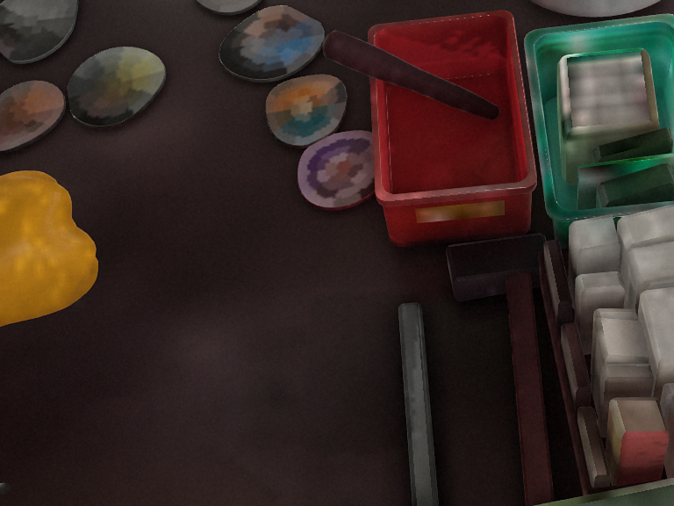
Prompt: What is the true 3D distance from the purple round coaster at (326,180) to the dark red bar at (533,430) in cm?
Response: About 22.8 cm.

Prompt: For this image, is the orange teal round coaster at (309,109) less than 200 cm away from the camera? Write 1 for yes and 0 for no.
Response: 1

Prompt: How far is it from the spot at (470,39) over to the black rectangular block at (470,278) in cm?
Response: About 17.7 cm.

